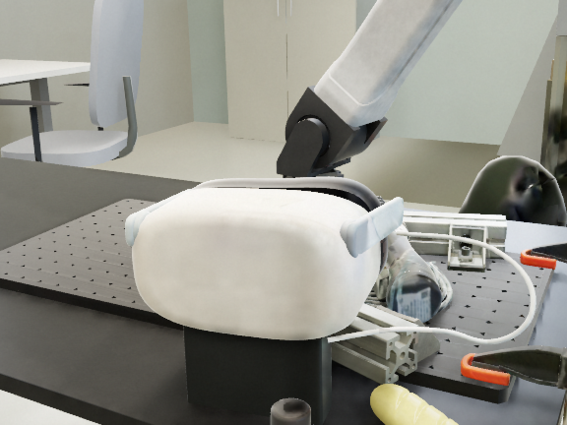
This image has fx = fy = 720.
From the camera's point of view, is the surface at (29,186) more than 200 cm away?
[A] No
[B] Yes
A

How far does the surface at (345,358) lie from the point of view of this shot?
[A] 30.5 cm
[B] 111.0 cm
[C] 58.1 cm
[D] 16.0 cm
C

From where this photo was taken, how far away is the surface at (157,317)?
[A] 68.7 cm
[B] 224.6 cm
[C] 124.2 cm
A

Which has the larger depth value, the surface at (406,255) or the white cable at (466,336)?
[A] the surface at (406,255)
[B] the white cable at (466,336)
A

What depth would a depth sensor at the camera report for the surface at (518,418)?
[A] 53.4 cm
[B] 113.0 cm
A

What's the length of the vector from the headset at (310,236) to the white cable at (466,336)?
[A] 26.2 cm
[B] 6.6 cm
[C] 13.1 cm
C

